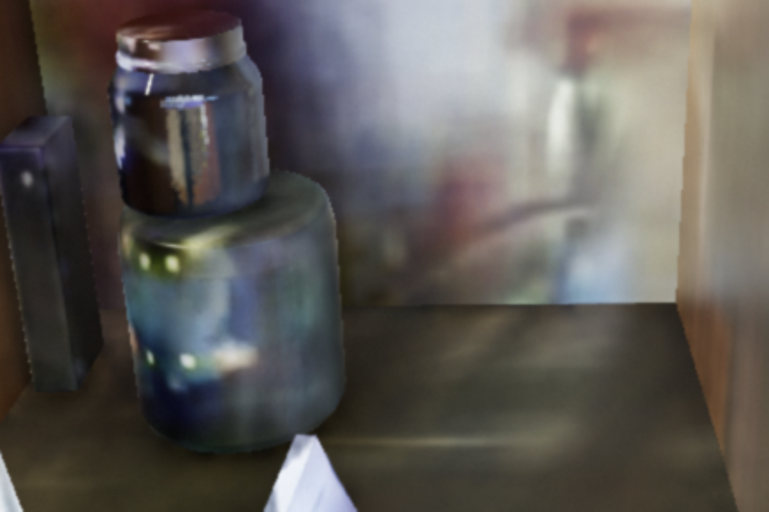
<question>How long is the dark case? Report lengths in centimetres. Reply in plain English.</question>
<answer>13.2 centimeters end to end.</answer>
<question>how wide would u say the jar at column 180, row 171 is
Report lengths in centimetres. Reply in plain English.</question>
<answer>Best guess: 6.4 centimeters.</answer>
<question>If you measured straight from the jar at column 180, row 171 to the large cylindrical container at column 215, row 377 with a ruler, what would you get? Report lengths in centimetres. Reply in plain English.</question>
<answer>The distance is about 8.8 centimeters.</answer>
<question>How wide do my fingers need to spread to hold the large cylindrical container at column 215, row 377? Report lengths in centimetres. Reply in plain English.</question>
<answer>9.2 centimeters, roughly.</answer>
